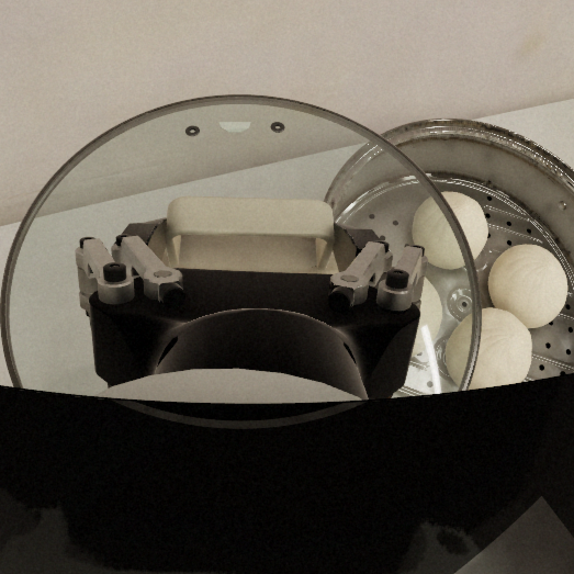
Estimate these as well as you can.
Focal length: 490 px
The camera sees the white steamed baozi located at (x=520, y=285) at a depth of thirty-eight centimetres.
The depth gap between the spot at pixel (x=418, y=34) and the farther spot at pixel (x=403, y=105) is thirteen centimetres.
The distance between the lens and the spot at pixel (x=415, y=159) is forty-five centimetres.
